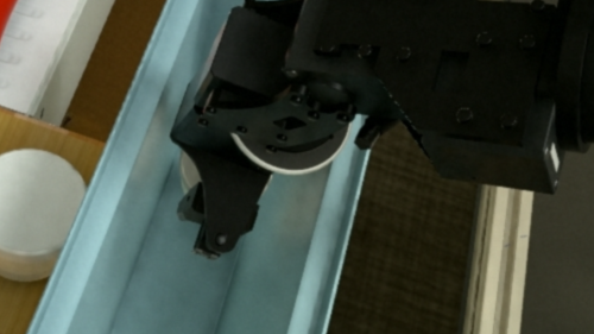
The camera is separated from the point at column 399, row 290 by 138.7 cm.
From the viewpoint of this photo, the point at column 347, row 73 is 29.1 cm away.
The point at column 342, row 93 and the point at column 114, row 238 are 14.5 cm apart.
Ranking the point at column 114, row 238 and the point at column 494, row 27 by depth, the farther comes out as the point at column 114, row 238.
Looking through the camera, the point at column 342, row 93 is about 29.9 cm away.
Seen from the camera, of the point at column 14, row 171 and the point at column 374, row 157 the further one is the point at column 374, row 157.
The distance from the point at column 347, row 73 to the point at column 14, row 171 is 23.1 cm.
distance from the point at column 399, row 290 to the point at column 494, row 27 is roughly 113.5 cm
